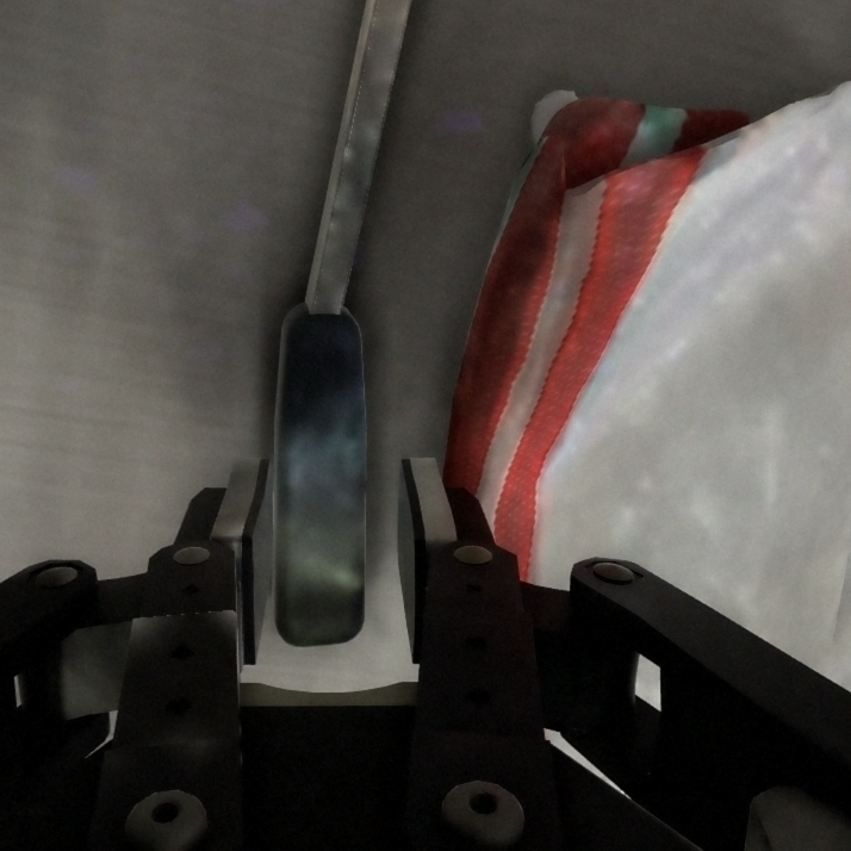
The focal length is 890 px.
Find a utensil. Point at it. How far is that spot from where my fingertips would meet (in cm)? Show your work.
Where the fingertips would meet: pixel (333, 505), depth ≈ 17.1 cm
Utensil: pixel (330, 448), depth ≈ 17.6 cm
Forward = object depth - fingertip depth = 17.6 - 17.1 = 0.5 cm
Right of the fingertips ≈ -0.1 cm
Down from the fingertips ≈ -1.1 cm
Distance = √(forward² + right² + down²) = √(0.5² + (-0.1)² + (-1.1)²) = 1.2 cm
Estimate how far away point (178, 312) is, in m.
0.178
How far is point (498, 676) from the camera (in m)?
0.091
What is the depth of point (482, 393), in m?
0.156
